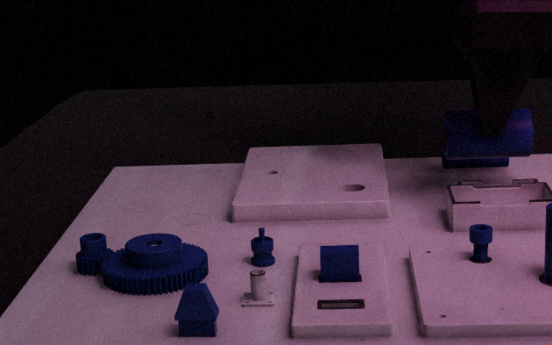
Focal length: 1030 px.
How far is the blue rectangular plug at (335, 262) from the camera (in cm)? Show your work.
Actual span ≈ 2.1 cm
Edges: (320, 263), (358, 262)
Span in the image = √((358 − 320)² + (263 − 262)²) = 38 px
Depth = focal length × actual span ÷ span in the image = 1030 × 2.1 ÷ 38 = 56.9 cm
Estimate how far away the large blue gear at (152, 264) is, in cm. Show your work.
Actual span ≈ 6.1 cm
Edges: (101, 269), (207, 259)
Span in the image = √((207 − 101)² + (269 − 259)²) = 106 px
Depth = focal length × actual span ÷ span in the image = 1030 × 6.1 ÷ 106 = 59.3 cm
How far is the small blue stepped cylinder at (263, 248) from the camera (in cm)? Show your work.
Actual span ≈ 2.3 cm
Edges: (263, 227), (263, 267)
Span in the image = 267 − 227 = 40 px
Depth = focal length × actual span ÷ span in the image = 1030 × 2.3 ÷ 40 = 59.2 cm
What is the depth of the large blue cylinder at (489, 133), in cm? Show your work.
Actual span ≈ 6.1 cm
Edges: (444, 135), (533, 132)
Span in the image = √((533 − 444)² + (135 − 132)²) = 89 px
Depth = focal length × actual span ÷ span in the image = 1030 × 6.1 ÷ 89 = 70.6 cm
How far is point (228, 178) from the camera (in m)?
0.80
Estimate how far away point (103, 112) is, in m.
1.07
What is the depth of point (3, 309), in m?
0.59
